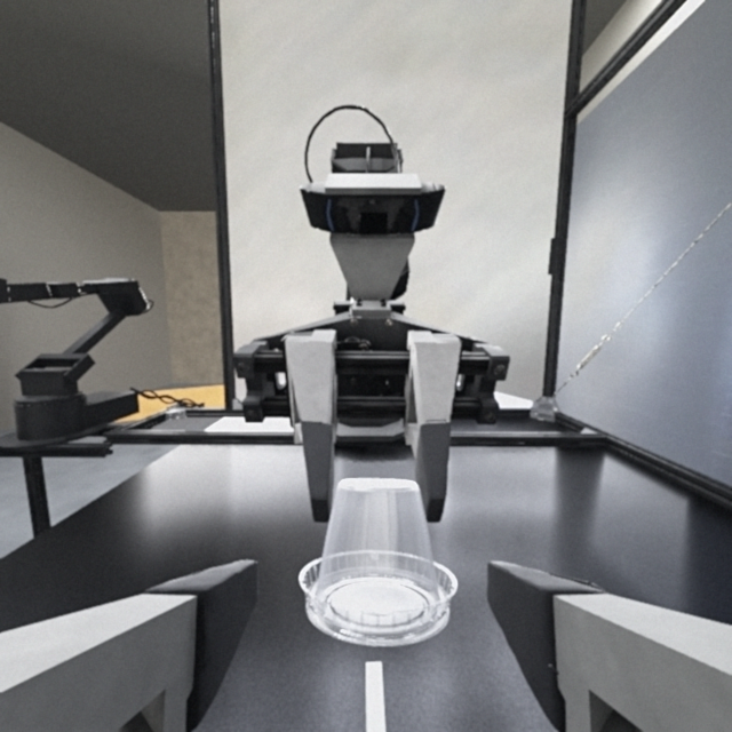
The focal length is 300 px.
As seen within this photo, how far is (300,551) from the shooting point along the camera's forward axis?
10.92 inches

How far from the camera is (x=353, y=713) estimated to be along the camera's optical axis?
161 millimetres

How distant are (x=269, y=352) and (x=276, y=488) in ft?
0.910

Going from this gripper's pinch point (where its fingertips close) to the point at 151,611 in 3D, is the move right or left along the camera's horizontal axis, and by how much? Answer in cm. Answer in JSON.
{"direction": "left", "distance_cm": 3.8}

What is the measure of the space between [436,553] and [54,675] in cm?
29.6

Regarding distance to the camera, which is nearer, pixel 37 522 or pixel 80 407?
pixel 80 407

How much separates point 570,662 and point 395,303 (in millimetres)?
215

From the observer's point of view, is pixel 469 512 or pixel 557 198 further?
pixel 557 198

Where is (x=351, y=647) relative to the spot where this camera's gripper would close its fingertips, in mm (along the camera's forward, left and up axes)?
(107, 11, -122)

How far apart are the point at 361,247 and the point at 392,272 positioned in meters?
0.026

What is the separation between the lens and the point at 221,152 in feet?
2.063

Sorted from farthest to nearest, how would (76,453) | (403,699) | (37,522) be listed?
(37,522) → (76,453) → (403,699)

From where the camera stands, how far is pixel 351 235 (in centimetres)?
19.7

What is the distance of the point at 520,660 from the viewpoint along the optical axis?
0.067 meters

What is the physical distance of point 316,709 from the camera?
0.162 m

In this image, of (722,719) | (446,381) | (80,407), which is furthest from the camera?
(80,407)

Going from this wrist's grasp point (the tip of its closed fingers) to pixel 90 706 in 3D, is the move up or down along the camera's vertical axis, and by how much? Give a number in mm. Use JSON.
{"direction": "up", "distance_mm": 17}

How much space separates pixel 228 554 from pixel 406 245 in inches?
11.90

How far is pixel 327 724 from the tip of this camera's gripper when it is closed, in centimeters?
14.6

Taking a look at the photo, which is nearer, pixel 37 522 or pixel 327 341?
pixel 327 341

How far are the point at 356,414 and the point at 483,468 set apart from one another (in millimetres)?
340

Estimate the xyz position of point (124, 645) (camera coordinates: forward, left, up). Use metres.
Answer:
(0.042, 0.034, -0.039)

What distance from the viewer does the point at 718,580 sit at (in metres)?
0.246

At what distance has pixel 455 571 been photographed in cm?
25.5

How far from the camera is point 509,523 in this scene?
31.9 centimetres

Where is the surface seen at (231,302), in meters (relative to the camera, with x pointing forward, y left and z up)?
(0.680, 0.303, 0.143)

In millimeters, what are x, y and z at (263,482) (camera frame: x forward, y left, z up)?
(404, 137, -155)
